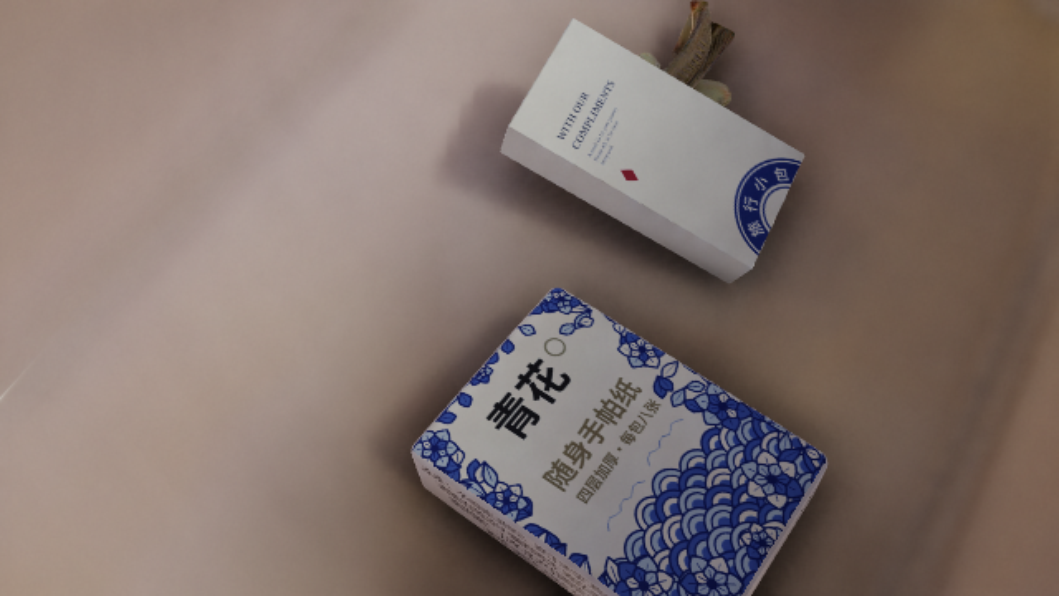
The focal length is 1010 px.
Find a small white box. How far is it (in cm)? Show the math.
Position in the image: (661, 133)
Edges: (533, 82), (772, 223)
Span in the image = √((772 − 533)² + (223 − 82)²) = 277 px
Real span ≈ 5.6 cm
Distance = focal length × real span ÷ span in the image = 1010 × 5.6 ÷ 277 = 20.4 cm
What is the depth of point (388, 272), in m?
0.213
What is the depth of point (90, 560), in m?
0.180
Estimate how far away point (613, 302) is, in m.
0.210
